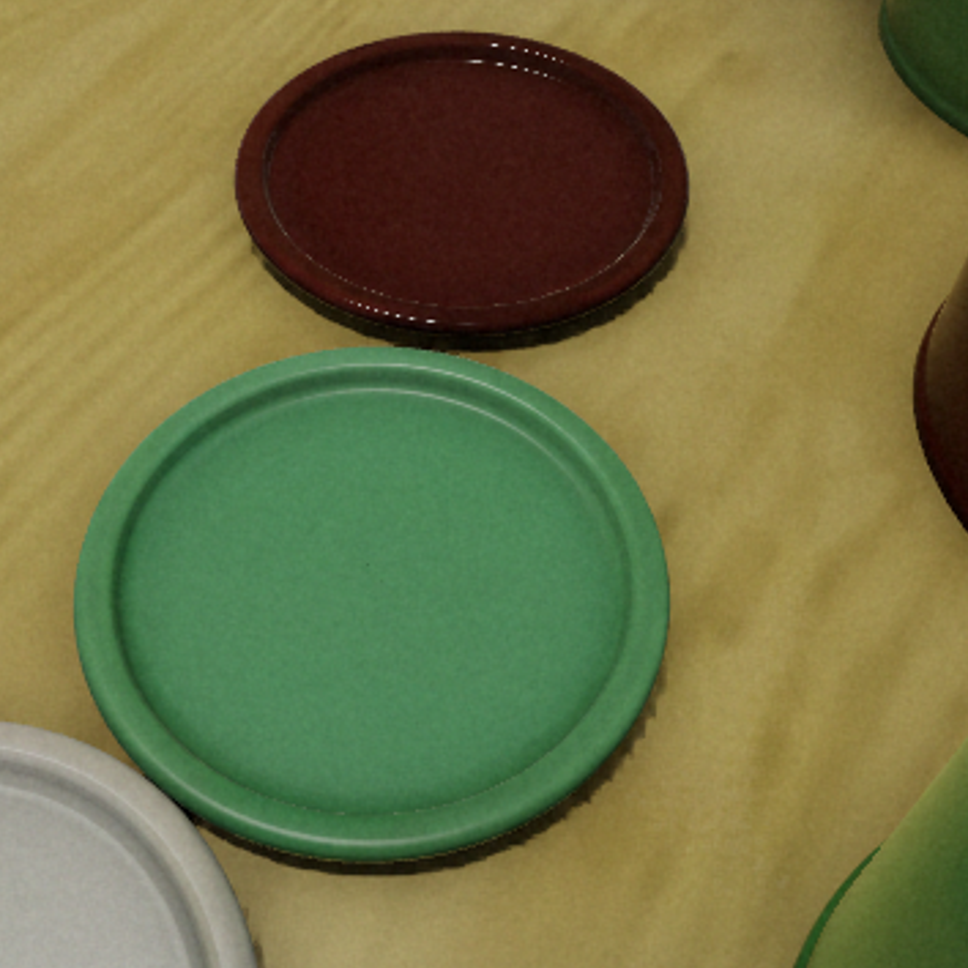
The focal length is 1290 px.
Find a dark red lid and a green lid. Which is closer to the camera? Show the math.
Dark red lid: pixel (518, 239), depth ~ 24.1 cm
Green lid: pixel (334, 665), depth ~ 18.5 cm
Comparison: 18.5 < 24.1
Answer: green lid
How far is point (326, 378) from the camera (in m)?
0.22
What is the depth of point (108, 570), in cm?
19.1
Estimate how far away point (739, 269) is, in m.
0.24
